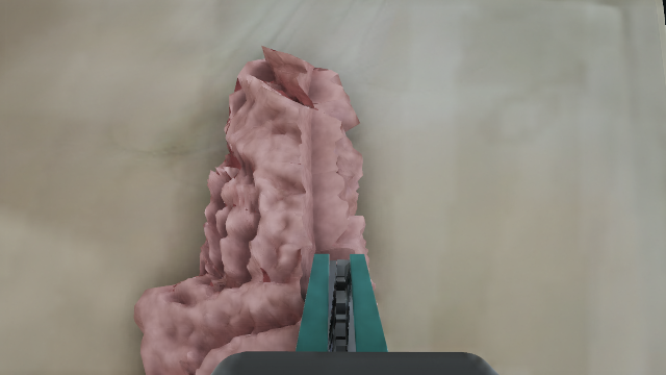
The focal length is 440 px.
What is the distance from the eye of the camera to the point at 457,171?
0.566ft

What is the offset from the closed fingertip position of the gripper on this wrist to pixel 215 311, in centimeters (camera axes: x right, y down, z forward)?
(-3.5, 0.6, 0.2)

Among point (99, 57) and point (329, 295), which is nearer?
point (329, 295)

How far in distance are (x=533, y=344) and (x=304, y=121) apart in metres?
0.110

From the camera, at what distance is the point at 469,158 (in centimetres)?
17.4

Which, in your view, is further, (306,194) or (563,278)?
(563,278)

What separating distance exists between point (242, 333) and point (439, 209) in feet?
0.280

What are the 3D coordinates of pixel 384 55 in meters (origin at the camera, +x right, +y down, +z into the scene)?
(0.022, -0.057, 0.189)

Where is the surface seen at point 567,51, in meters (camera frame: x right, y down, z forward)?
(0.101, -0.059, 0.190)

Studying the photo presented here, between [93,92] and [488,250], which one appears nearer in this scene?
[488,250]

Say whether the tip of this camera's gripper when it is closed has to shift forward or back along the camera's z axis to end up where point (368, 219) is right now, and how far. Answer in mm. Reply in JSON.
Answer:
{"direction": "forward", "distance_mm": 44}

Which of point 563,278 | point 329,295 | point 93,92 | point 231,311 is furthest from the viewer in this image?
point 93,92

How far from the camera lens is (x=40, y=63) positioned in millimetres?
187

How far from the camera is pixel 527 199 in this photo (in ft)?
0.555

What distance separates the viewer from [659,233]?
0.542 feet

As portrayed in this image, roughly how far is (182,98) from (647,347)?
0.197m

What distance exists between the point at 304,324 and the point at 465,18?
16.0 centimetres

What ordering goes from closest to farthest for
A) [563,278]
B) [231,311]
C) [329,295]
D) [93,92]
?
[329,295] → [231,311] → [563,278] → [93,92]

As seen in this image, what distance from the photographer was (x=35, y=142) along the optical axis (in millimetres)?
176

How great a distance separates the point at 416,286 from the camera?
0.159 meters

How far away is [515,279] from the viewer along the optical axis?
0.160m

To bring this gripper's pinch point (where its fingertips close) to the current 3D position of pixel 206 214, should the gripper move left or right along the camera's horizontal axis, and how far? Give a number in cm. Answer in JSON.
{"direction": "left", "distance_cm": 4.1}

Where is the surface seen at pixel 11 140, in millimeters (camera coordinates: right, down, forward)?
(-129, -19, 176)

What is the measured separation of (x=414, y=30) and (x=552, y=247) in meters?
0.106

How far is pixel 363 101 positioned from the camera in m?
0.182

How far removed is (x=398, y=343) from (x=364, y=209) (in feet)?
0.161

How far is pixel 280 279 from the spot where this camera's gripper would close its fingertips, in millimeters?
17
